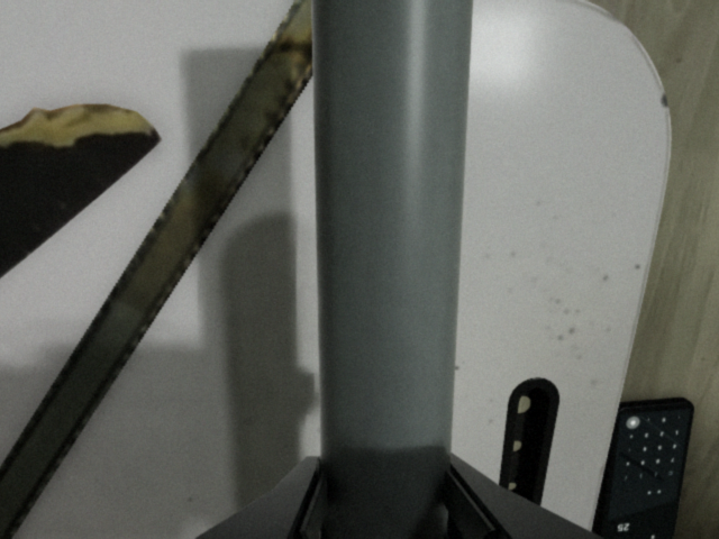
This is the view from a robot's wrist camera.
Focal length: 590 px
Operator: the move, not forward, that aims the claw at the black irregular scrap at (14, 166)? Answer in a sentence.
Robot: The gripper is lined up with the black irregular scrap at (14, 166) once it moves 12.4 centimeters left and 8.1 centimeters up.
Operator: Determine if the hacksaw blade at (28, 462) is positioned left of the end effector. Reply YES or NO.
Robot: YES
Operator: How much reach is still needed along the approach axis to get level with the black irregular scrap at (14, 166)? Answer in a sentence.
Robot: The forward offset of the black irregular scrap at (14, 166) from the gripper's fingertips along the gripper's axis is 6.2 centimeters.
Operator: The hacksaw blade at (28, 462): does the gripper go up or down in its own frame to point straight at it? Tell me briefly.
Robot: Go down.
